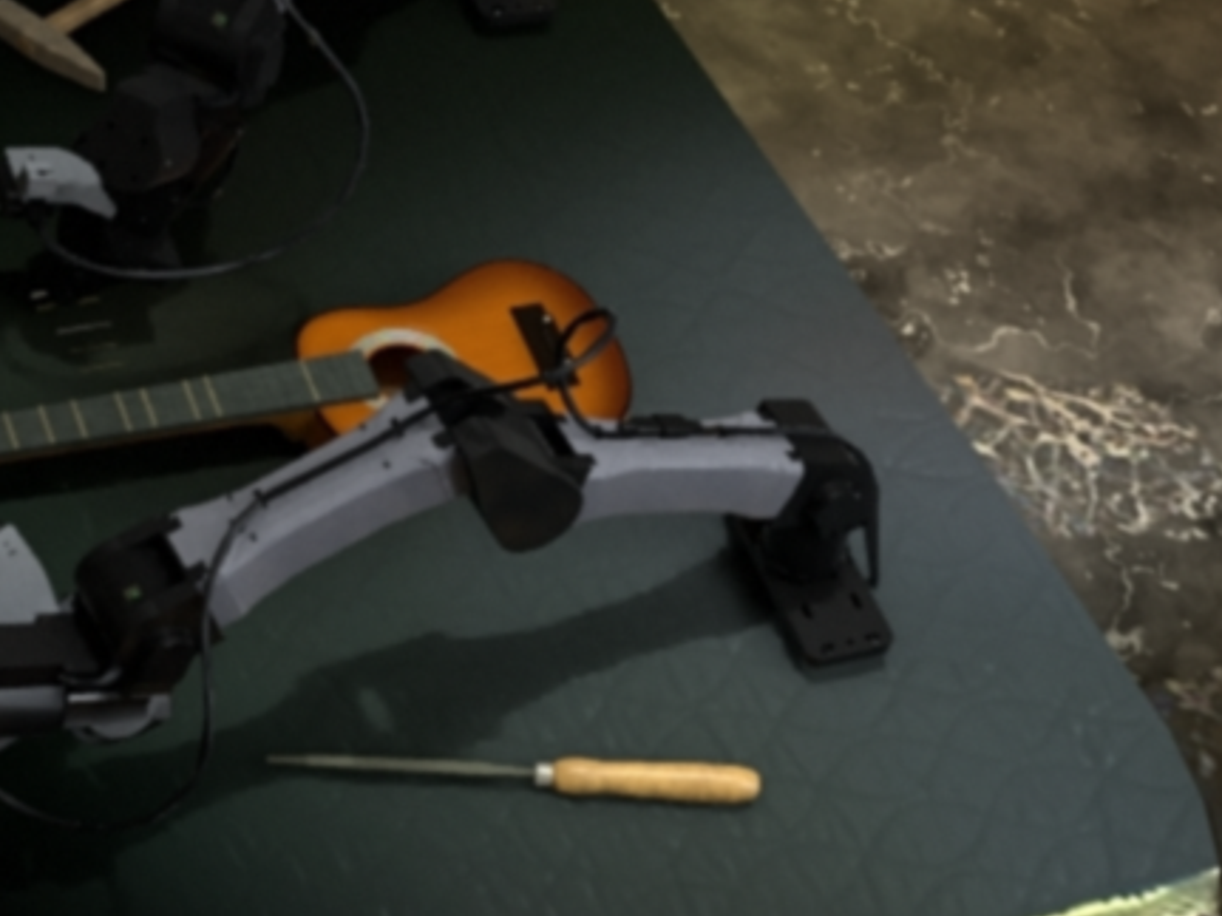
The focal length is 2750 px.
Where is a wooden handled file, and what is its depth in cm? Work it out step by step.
Location: (599, 775)
Endpoints: (283, 757), (759, 785)
Apparent size = √((759 − 283)² + (785 − 757)²) = 477 px
Actual size ≈ 32.7 cm
Depth = focal length × actual size / apparent size = 2750 × 32.7 / 477 = 188.5 cm
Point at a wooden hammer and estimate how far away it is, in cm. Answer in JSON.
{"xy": [41, 41], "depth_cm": 222.3}
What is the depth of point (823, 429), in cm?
192.9
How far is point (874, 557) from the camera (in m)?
2.047
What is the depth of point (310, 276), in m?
2.157
